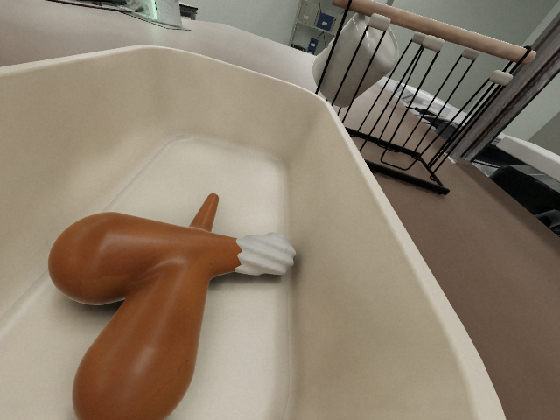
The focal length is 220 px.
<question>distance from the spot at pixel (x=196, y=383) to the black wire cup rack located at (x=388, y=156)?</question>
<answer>16.1 inches</answer>
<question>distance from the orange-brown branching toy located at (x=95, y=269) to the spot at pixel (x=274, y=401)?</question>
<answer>2.6 inches</answer>
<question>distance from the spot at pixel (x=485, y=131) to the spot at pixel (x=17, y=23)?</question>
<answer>35.3 inches</answer>
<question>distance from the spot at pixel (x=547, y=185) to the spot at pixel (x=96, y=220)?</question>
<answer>23.1 inches</answer>
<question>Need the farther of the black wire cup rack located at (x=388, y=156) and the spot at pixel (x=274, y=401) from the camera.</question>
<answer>The black wire cup rack located at (x=388, y=156)</answer>
